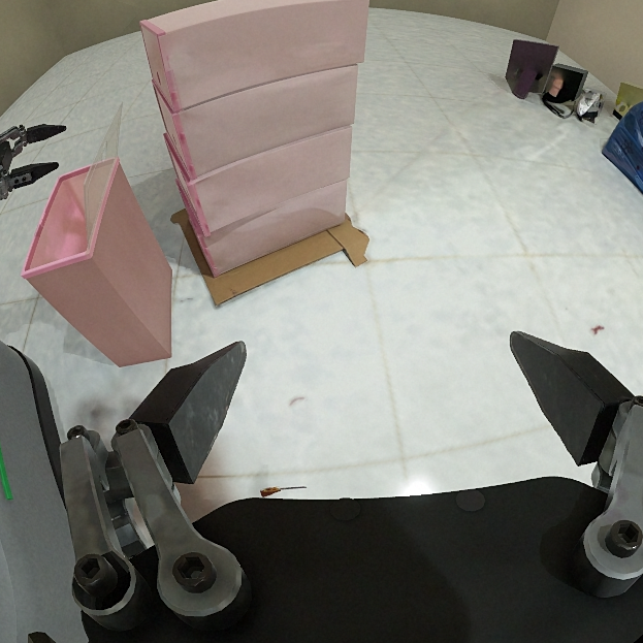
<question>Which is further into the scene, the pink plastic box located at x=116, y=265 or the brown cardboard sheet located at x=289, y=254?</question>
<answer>The brown cardboard sheet</answer>
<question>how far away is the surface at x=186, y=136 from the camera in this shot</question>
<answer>About 16.7 inches</answer>
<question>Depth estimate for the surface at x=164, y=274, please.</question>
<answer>About 25.6 inches</answer>
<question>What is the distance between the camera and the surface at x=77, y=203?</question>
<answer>About 19.5 inches</answer>
